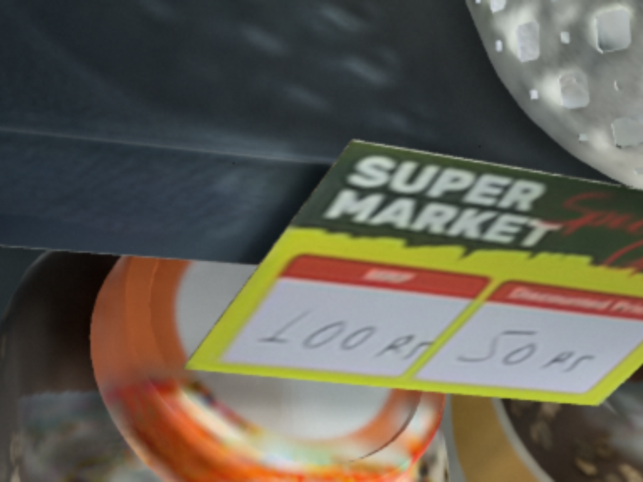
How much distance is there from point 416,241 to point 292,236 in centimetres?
2.5

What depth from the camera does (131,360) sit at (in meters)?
0.448

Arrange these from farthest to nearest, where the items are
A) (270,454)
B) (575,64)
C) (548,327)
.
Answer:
(270,454) → (548,327) → (575,64)

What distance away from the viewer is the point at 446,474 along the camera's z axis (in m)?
0.518

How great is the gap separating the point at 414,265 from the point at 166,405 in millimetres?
136

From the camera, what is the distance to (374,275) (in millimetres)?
326

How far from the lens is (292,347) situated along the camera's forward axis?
34.0cm

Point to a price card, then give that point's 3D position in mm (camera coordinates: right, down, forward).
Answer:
(411, 223), at (16, -3, 315)

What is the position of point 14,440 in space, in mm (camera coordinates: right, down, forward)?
(-85, 55, 482)

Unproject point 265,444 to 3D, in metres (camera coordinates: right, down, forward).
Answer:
(-0.015, 0.053, 0.452)

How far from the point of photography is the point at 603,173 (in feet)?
1.043

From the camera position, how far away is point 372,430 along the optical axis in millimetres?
470

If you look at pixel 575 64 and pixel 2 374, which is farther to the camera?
pixel 2 374

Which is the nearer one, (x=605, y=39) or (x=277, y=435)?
(x=605, y=39)

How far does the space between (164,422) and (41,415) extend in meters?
0.045

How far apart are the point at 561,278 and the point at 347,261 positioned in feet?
0.154

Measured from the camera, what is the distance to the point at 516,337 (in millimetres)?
355

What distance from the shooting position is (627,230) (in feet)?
1.089
